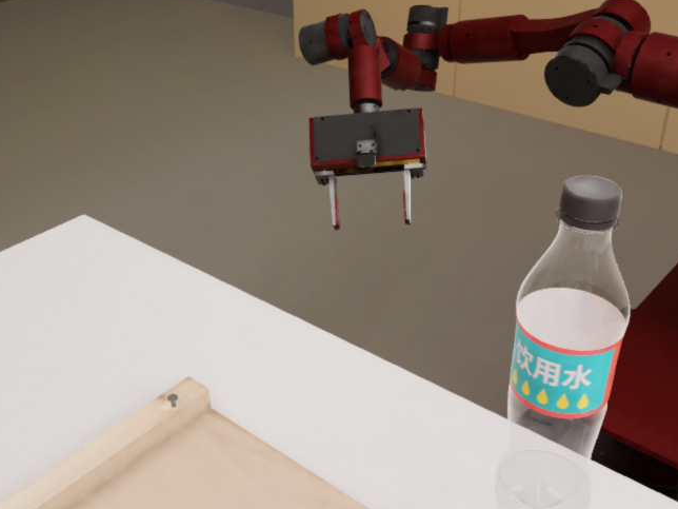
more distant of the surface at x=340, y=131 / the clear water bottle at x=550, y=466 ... the surface at x=340, y=131
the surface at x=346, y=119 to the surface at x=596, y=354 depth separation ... 73.1 centimetres
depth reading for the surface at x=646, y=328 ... 133.5 centimetres
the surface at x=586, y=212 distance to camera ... 42.8 centimetres
